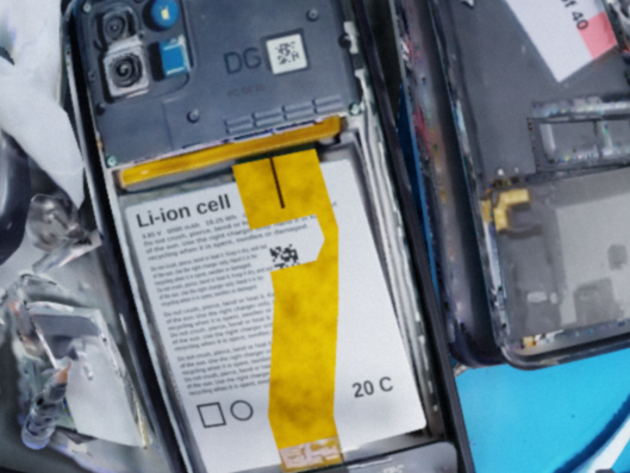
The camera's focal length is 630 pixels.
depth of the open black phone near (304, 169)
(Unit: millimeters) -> 157 mm.
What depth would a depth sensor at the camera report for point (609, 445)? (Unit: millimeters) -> 178 mm or so.
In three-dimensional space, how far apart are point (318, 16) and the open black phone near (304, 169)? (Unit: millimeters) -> Best guess: 39 mm.
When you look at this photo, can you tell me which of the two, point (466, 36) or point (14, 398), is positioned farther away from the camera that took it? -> point (14, 398)
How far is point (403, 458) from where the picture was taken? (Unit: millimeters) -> Looks like 164 mm.
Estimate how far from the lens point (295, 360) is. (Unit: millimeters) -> Approximately 163 mm.
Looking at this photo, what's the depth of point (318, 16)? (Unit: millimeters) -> Depth: 151 mm.
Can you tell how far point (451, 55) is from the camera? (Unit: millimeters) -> It's roughly 150 mm from the lens.
